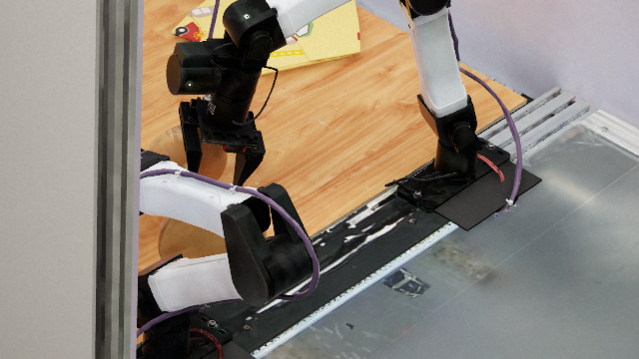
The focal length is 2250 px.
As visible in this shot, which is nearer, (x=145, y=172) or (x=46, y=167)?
(x=46, y=167)

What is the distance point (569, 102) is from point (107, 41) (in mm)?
1518

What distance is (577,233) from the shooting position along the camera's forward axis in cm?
329.8

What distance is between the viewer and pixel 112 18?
84.88 inches

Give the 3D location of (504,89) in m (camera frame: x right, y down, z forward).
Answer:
(0.296, -0.144, 3.586)

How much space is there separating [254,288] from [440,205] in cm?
66.2

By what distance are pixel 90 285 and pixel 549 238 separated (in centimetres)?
111.0

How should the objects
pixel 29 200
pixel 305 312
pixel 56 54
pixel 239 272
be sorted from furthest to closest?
pixel 305 312, pixel 239 272, pixel 29 200, pixel 56 54

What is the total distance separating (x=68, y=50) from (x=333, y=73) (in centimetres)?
142.9

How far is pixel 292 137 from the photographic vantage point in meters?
3.442

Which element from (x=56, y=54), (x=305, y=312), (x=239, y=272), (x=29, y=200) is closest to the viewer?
(x=56, y=54)

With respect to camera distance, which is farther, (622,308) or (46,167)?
(622,308)

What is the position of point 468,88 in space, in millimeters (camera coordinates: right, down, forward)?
(238, -146, 3581)

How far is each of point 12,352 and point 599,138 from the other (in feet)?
4.221

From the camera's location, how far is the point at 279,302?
3128 mm

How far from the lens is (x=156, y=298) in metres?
2.910

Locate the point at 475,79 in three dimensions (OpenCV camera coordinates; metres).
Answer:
(0.233, -0.150, 3.355)

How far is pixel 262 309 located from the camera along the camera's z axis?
3.114 m

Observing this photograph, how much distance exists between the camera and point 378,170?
339.1 centimetres

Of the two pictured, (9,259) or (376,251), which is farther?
(376,251)

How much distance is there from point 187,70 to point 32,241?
0.720 meters

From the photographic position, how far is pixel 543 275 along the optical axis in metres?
3.215

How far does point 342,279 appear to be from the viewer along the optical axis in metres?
3.176
